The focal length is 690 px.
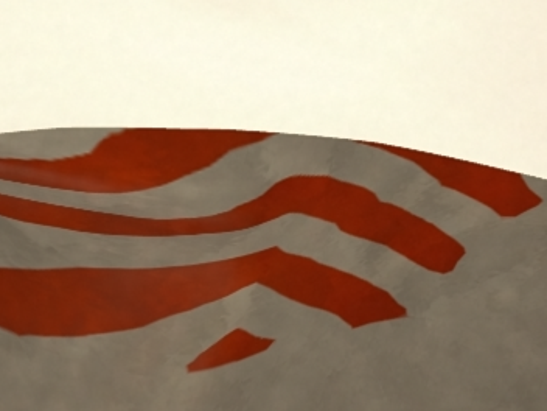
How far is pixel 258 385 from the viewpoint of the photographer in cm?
22.2

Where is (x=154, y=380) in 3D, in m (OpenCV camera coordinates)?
(-0.030, 0.044, 0.176)

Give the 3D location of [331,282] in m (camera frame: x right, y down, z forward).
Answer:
(0.019, 0.025, 0.220)

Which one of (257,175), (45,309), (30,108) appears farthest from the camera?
(45,309)

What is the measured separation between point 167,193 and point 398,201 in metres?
0.106

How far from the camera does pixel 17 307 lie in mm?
166

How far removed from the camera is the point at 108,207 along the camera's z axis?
0.384ft

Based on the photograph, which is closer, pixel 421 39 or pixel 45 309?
pixel 421 39

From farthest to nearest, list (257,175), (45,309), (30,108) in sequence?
1. (45,309)
2. (257,175)
3. (30,108)

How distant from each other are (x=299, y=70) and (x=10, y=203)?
0.417 ft

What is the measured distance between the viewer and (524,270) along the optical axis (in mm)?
255

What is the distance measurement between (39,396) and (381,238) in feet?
0.356

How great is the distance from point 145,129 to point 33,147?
19 millimetres

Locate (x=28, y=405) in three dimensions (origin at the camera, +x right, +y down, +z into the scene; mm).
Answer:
(-62, 51, 180)

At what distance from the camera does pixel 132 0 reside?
0.091 feet

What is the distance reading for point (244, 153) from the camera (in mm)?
128

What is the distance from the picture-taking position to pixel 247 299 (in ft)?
0.595

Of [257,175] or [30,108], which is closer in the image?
[30,108]

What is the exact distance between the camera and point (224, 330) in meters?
0.183

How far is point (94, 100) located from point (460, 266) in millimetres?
247

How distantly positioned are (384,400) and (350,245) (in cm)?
8.9

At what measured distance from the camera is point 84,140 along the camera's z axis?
0.099 metres
